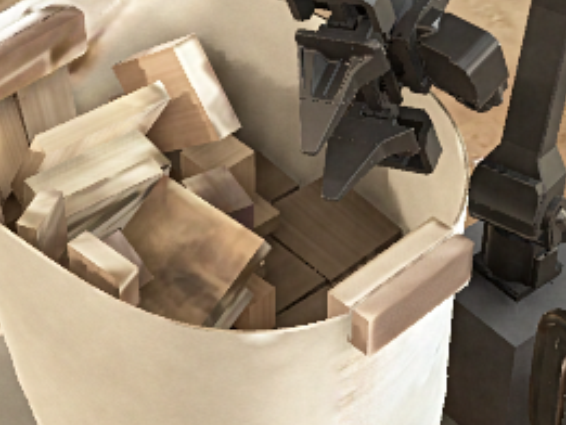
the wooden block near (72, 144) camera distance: 1.32 meters.
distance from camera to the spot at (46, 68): 1.38 meters.
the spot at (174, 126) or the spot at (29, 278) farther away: The spot at (174, 126).
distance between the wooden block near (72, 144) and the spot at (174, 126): 0.11 meters.
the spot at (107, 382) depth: 1.23 meters.
